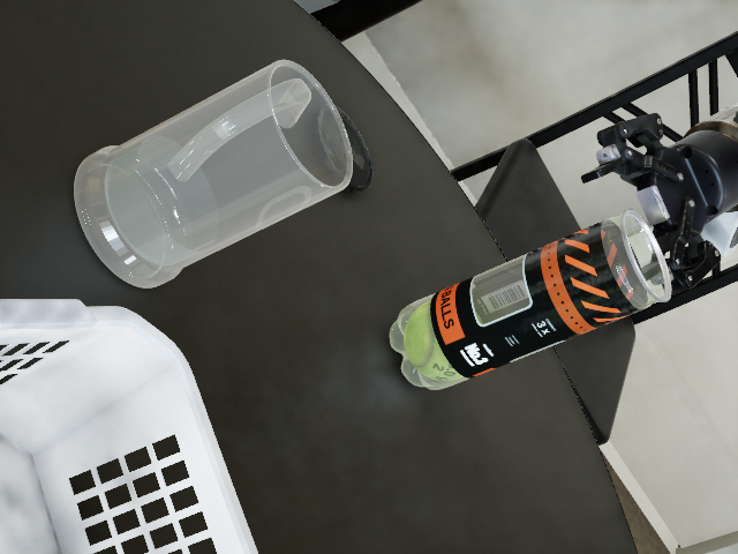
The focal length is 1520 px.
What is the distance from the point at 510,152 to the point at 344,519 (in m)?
1.598

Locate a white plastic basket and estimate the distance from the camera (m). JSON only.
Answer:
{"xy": [102, 398], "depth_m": 0.780}

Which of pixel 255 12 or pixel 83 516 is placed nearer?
pixel 83 516

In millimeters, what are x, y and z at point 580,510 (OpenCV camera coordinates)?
(197, 218, 1414)

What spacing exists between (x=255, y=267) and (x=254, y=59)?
0.205 metres

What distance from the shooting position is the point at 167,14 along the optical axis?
1.112 m

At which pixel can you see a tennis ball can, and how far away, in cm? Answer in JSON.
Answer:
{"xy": [551, 298], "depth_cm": 113.7}

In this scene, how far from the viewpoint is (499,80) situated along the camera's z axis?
124.83 inches

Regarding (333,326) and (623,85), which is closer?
(333,326)

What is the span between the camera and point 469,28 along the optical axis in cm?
311.9

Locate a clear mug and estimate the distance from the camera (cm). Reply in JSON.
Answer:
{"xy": [135, 200], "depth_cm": 90.6}

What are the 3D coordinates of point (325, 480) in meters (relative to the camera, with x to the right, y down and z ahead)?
(-0.030, 0.141, 1.052)

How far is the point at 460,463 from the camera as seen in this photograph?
124.0 cm

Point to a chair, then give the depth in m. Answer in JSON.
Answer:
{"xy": [529, 192], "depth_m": 2.550}

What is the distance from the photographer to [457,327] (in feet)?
3.847

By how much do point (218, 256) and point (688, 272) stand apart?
43.5 cm

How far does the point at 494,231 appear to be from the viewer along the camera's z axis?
2.347 metres

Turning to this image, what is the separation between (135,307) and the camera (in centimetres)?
93.9

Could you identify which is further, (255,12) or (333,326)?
(255,12)

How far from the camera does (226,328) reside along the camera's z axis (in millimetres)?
1018

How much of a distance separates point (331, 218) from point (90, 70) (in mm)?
277
